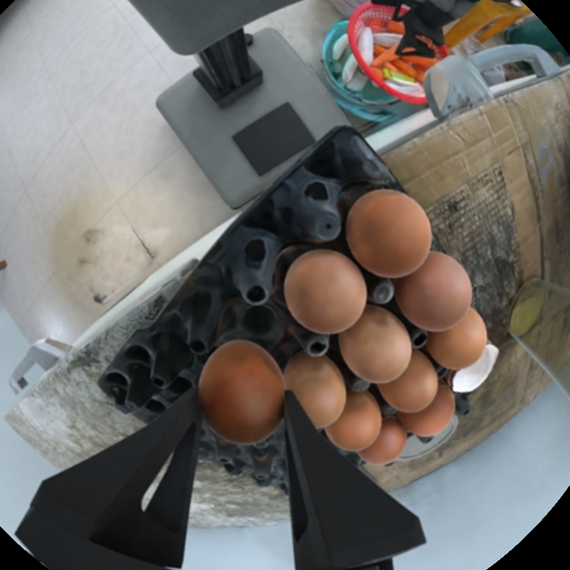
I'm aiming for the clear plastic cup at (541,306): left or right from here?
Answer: Relative to the gripper, the clear plastic cup at (541,306) is on the right.
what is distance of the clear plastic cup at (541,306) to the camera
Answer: Seen from the camera, the clear plastic cup at (541,306) lies at a depth of 14.7 cm.
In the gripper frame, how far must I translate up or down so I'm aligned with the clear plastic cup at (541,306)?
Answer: The up/down move of the end effector in its own frame that lines it up with the clear plastic cup at (541,306) is 0.2 cm up.
